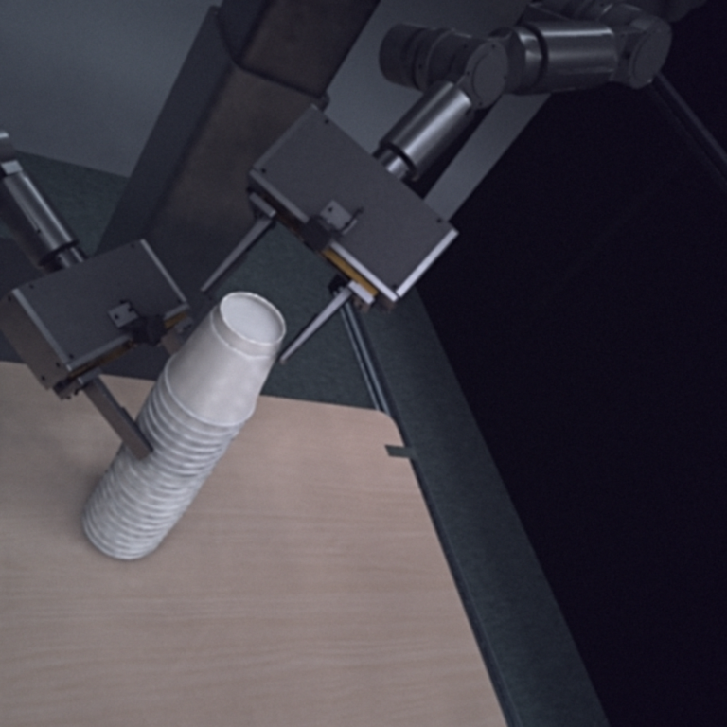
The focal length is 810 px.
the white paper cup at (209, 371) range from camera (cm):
67
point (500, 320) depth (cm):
248
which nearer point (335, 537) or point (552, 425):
point (335, 537)
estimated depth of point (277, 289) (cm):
256
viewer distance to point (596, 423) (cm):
209
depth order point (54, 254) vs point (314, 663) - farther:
point (314, 663)
